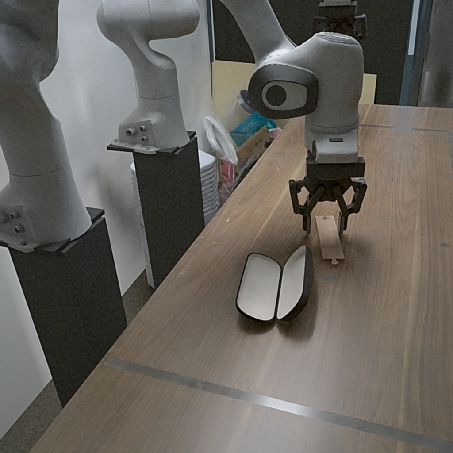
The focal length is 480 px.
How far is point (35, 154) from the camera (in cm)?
84.4
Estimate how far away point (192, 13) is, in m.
1.185
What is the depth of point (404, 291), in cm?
74.9
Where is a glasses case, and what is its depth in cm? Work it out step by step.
Location: (297, 290)
Opposite edges: (238, 283), (313, 283)
Apparent size = 313 - 238 = 75 px
Real size ≈ 11.9 cm
Distance = focal length × real size / apparent size = 480 × 11.9 / 75 = 76.2 cm
